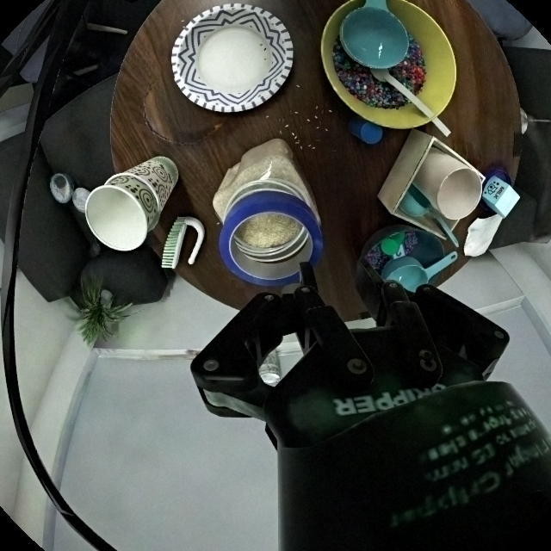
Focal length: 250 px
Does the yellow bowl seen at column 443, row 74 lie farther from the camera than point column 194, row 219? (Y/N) N.
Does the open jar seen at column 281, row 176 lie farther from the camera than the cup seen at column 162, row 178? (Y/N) N.
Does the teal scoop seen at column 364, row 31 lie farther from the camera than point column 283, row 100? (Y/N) N.
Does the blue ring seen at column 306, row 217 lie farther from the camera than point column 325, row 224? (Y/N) N.
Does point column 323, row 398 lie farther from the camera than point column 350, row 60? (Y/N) N.
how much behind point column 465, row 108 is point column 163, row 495 0.361 metres farther.
